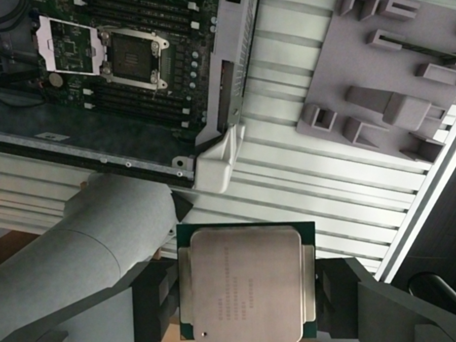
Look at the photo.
> Tell me how to nudge the arm so it's aiming right at the memory module located at 413,47.
1: right 21.3 cm; up 17.9 cm
2: left 21.3 cm; up 17.9 cm
3: left 21.3 cm; down 17.9 cm
4: right 21.3 cm; down 17.9 cm
1
> Say how the jaws should travel, in their own frame, to arrive at the parts holder tray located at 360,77.
1: left 15.9 cm; up 15.1 cm; forward 24.0 cm
2: right 15.9 cm; down 15.1 cm; forward 24.0 cm
3: right 15.9 cm; up 15.1 cm; forward 24.0 cm
4: left 15.9 cm; down 15.1 cm; forward 24.0 cm
3
> What's the along-axis gap between the gripper tips and the memory module located at 413,47?
1: 20.7 cm
2: 12.3 cm
1
